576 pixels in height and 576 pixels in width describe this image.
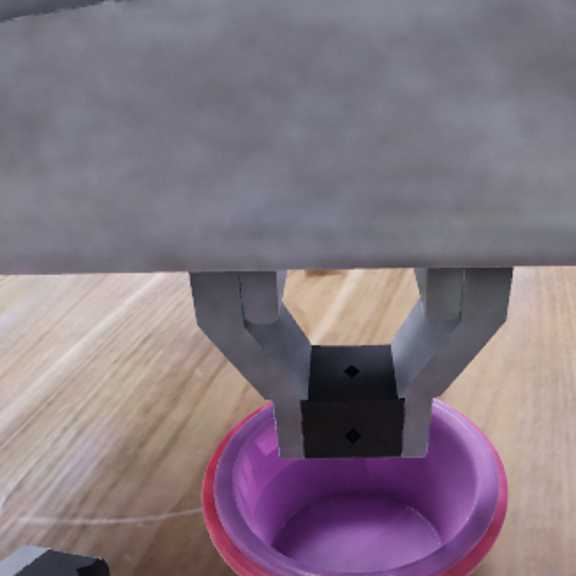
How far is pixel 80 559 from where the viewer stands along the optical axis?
80 millimetres

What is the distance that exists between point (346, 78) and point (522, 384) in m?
0.180

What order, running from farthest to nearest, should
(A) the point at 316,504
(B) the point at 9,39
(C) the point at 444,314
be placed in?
(A) the point at 316,504 > (C) the point at 444,314 > (B) the point at 9,39

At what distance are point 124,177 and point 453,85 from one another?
0.044m

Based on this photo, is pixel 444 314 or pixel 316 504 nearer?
pixel 444 314

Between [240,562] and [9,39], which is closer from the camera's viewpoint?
[9,39]

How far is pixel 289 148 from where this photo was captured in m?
0.069

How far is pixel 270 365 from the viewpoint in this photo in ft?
0.314

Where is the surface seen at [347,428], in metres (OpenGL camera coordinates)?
(0.011, -0.026, -0.102)

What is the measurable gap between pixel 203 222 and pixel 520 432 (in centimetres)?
15.8

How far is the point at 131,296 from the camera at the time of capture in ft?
0.983

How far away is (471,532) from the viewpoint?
0.326 feet

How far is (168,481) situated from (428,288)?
5.16 inches

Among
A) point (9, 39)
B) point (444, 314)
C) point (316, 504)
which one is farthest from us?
point (316, 504)

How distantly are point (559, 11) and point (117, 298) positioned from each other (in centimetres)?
27.5

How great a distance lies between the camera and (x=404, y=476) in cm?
14.7

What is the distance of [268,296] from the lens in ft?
0.290

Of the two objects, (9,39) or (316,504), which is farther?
(316,504)

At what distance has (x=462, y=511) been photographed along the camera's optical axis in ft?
0.401

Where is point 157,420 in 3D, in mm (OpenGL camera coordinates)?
(-50, -50, -209)

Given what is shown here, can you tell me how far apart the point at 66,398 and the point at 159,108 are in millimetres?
186

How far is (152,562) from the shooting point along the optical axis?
0.495 feet

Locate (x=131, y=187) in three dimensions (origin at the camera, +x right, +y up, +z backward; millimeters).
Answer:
(-21, 13, -73)
